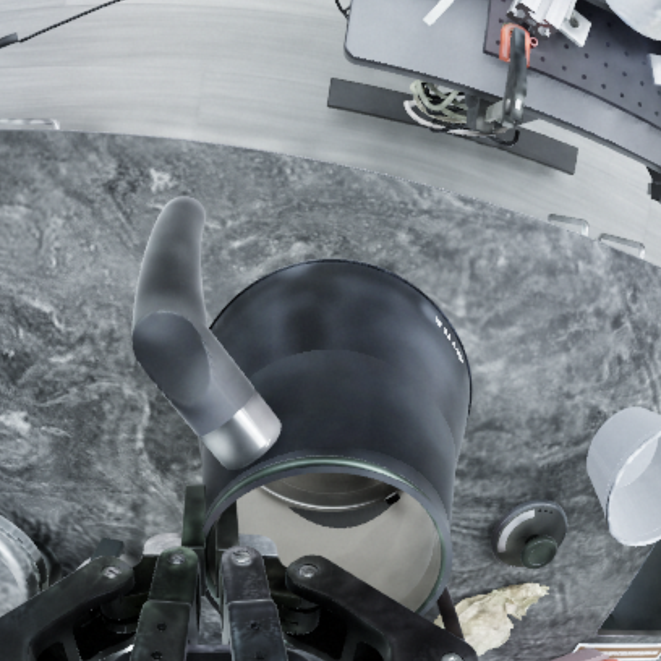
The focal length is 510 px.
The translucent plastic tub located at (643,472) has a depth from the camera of 0.447m.
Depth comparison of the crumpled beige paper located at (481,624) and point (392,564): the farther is the crumpled beige paper located at (481,624).
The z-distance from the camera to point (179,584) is 0.116m.
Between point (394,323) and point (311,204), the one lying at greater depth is point (311,204).
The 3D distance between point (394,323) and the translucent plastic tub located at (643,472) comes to 0.399m.
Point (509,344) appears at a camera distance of 0.415m.
